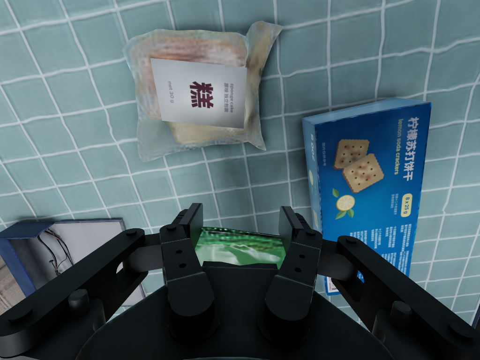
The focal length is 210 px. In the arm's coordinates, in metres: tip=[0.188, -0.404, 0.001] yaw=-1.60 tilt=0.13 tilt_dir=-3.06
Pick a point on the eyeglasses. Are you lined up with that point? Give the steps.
Eyeglasses: pixel (58, 252)
Spot straight below the gripper: (241, 171)
Offset right in the picture ≈ -0.237 m
Offset up in the picture ≈ -0.118 m
Picture right, in the arm's axes = (cos(yaw), sin(yaw)) = (cos(-1.60), sin(-1.60)) = (-0.029, -1.000)
Picture up, in the arm's axes = (-sin(yaw), cos(yaw)) = (1.000, -0.029)
Move = offset right * picture right + offset up * picture up = -0.237 * (-0.029, -1.000) + (-0.118) * (1.000, -0.029) = (-0.111, 0.240) m
Target = tip + move = (0.188, -0.404) + (-0.111, 0.240) = (0.077, -0.164) m
Distance to move = sqrt((-0.111)^2 + 0.240^2) = 0.264 m
Lined up (within 0.02 m)? 0.264 >= 0.02, so no
